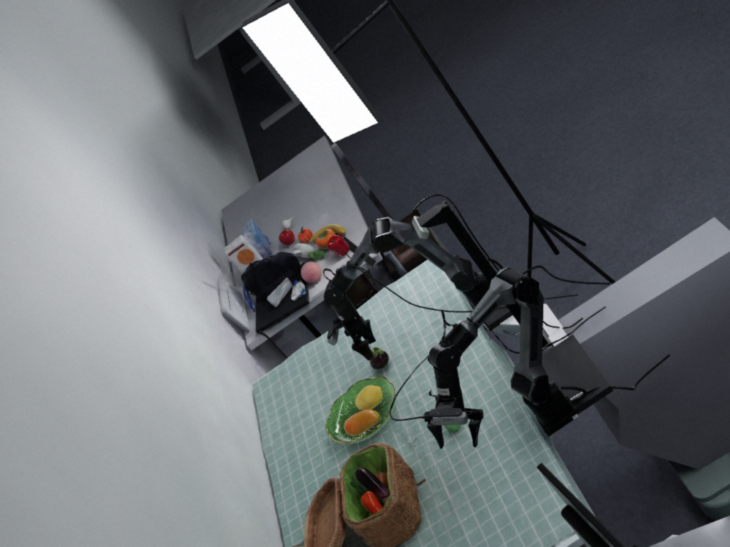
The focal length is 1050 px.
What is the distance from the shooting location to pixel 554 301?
13.999 feet

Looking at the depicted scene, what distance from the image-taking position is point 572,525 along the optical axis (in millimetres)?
2055

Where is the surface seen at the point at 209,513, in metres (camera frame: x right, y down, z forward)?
(-0.395, 0.611, 2.678)

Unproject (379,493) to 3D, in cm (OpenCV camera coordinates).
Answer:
(3.8, 57.9, 276.3)

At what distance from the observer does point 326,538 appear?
281.2 cm

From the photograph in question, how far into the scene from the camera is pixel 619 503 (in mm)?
3374

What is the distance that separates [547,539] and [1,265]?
1.438 m

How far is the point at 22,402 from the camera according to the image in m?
2.174

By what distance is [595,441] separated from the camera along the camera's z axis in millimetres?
3614

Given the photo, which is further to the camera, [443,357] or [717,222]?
[717,222]

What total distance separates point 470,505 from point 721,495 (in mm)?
857

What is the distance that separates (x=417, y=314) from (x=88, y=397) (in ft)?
4.088

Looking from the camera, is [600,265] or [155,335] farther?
[600,265]

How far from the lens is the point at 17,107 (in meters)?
3.330

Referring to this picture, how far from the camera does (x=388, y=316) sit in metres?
3.479

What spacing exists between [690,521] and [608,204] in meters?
1.708

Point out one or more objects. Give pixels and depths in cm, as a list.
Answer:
- orange yellow mango (361, 425): 307.7 cm

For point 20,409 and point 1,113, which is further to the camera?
point 1,113
